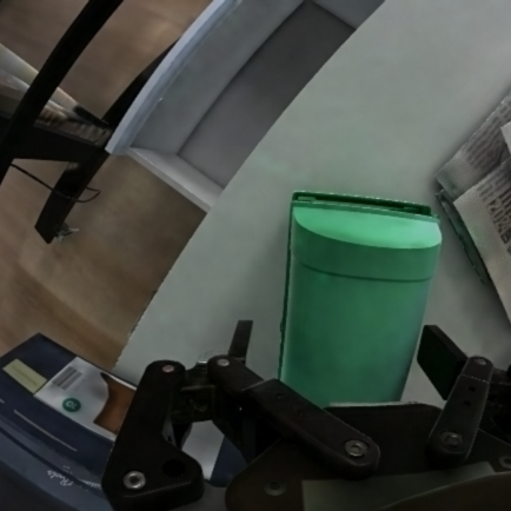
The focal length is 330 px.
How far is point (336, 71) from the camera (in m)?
0.185
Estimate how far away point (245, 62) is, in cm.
58.0
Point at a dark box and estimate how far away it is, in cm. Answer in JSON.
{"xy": [81, 406], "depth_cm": 20.4}
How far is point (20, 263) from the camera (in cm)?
85.6
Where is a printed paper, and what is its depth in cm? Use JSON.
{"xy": [469, 165], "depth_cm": 19.3}
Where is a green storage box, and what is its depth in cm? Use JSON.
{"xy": [346, 258], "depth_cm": 12.8}
